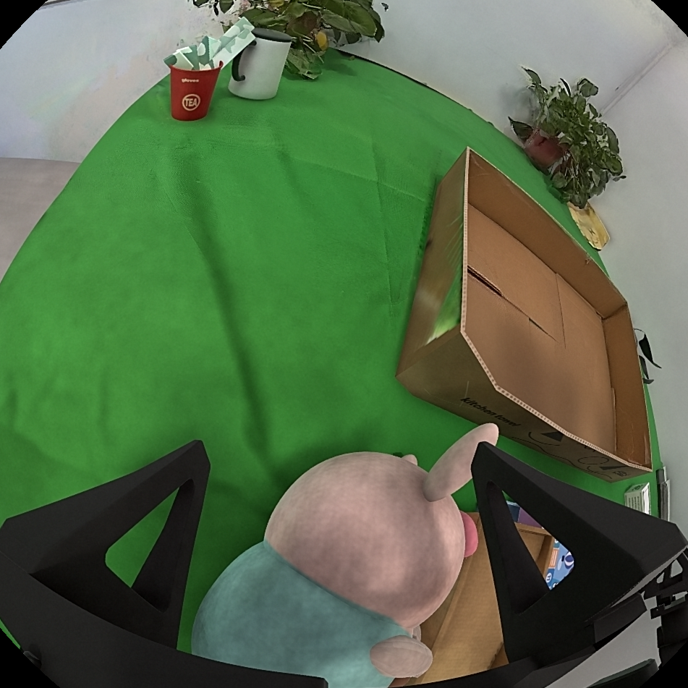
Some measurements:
Measured from the camera, the large brown cardboard box @ 547,390 is 0.325 metres away.
The estimated depth of the green potted plant @ 342,15 from the camera is 0.389 metres.
The distance between the camera and the red cup @ 189,103 comes out to 0.277 metres.
Comparing the white lidded mug @ 259,79 and the surface at 265,436, the more distant object is the white lidded mug @ 259,79.
The surface at 569,531 lies at roughly 0.048 metres from the camera.
The surface at 349,94 is at a depth of 0.490 metres.
